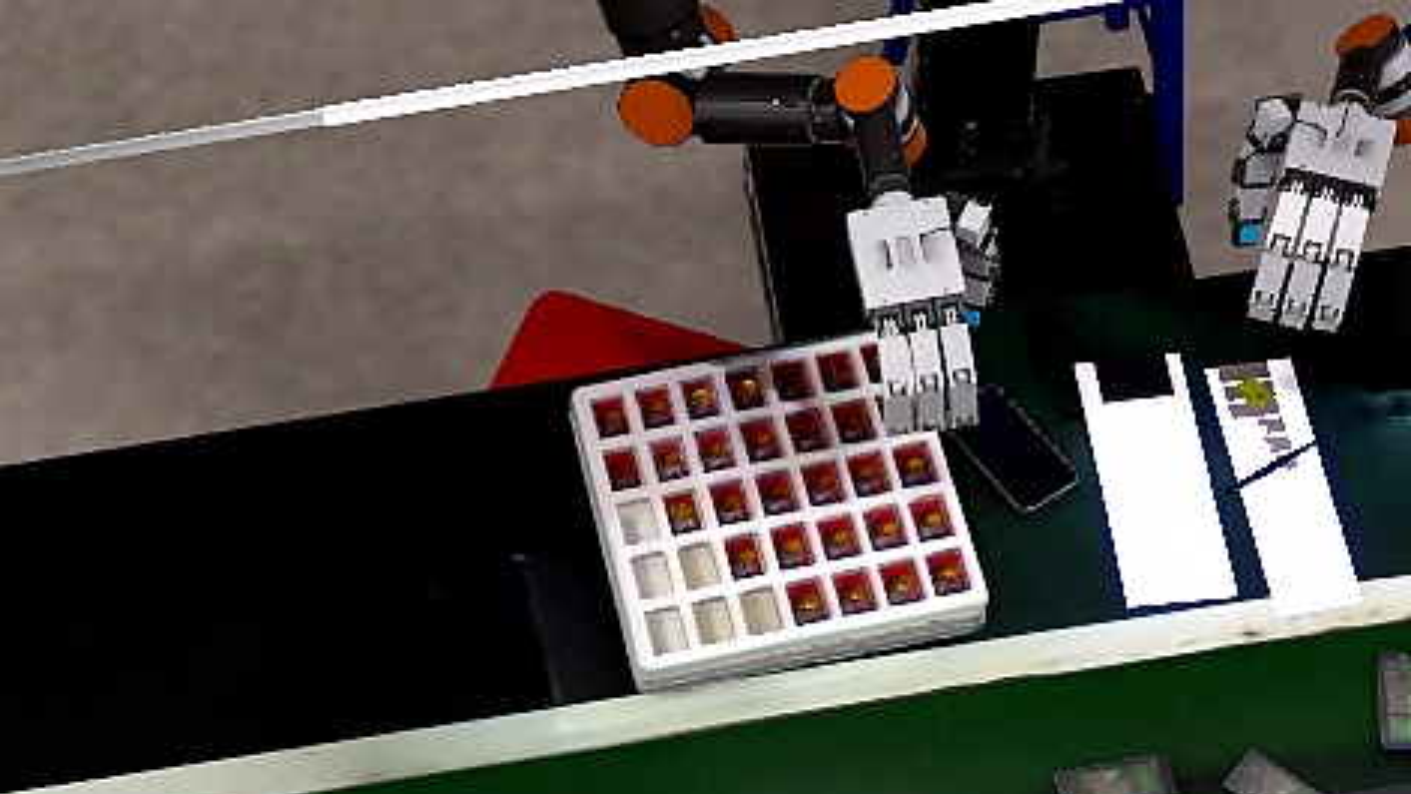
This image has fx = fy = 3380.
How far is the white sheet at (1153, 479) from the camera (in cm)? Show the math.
Actual span ~ 11.4 cm
Edge pixels: (1102, 491), (1206, 468)
Span in pixels = sqrt((1206 - 1102)**2 + (491 - 468)**2) = 107 px
Depth = focal length * actual span / span in pixels = 3380 * 11.4 / 107 = 360.1 cm
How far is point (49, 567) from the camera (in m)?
3.645
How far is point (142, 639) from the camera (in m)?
3.590
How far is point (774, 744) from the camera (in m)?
3.469
